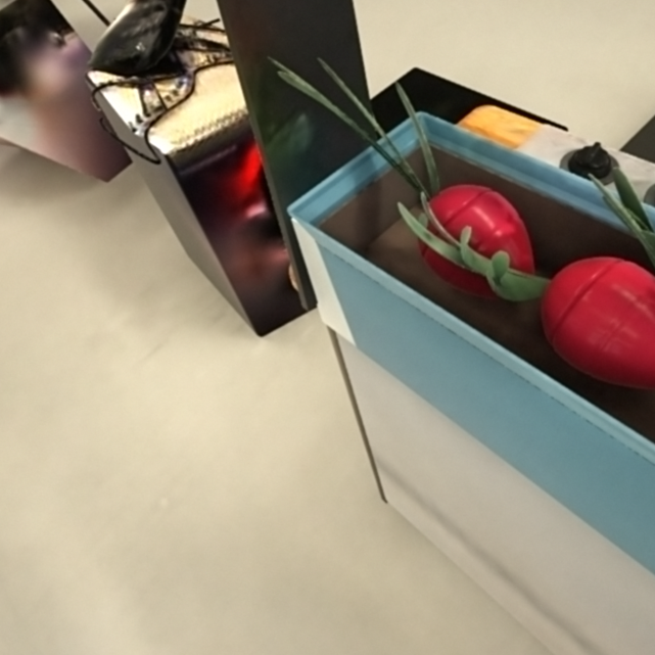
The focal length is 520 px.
Between the toy radish at column 618, row 345 and pixel column 300, row 621, the one that lies farther from the camera is pixel column 300, row 621.
Seen from the camera, pixel column 122, row 443 lies at a depth of 41 in.
Measured from the camera, pixel column 500, row 71 is 59 in away.
From the viewpoint of this photo, pixel column 230, row 486 is 38 in away.
The toy radish at column 618, row 345 and pixel column 89, row 438 sit about 42 in from each other.
Pixel column 50, row 369 and pixel column 230, row 486 are 20 in apart.
